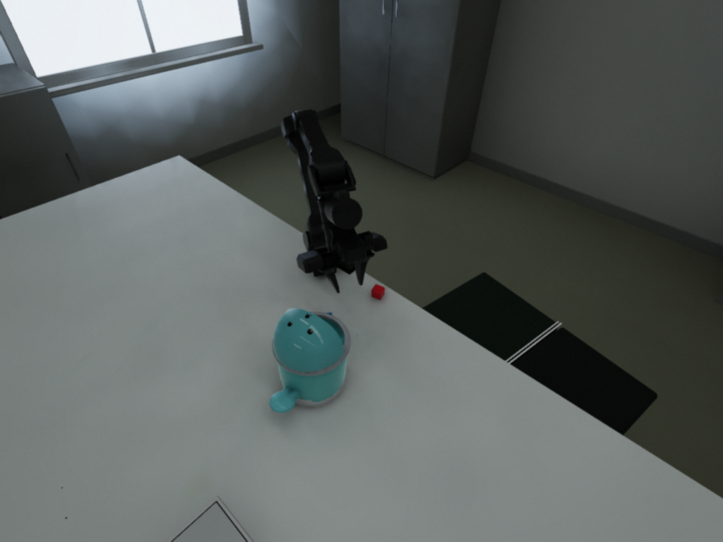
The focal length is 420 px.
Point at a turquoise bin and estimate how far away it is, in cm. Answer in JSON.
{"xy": [311, 370], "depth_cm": 73.6}
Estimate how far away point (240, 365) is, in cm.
89.1
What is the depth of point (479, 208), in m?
2.69
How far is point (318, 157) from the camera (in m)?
0.81
